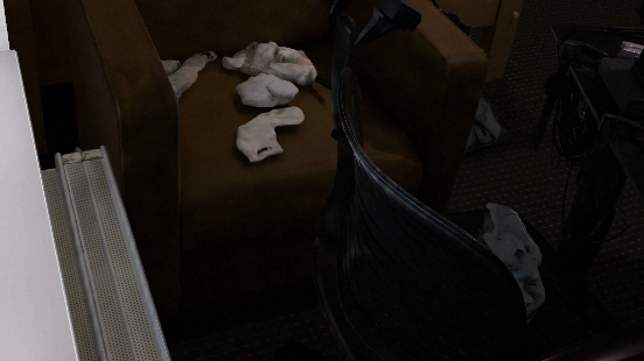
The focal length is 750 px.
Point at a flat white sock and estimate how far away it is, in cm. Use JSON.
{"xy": [256, 149], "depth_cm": 159.4}
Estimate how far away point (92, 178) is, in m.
1.27
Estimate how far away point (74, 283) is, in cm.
108.7
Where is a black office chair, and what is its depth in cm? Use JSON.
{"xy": [357, 218], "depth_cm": 115.5}
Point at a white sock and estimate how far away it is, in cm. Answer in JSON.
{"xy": [271, 93], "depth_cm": 172.1}
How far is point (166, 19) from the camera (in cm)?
182.1
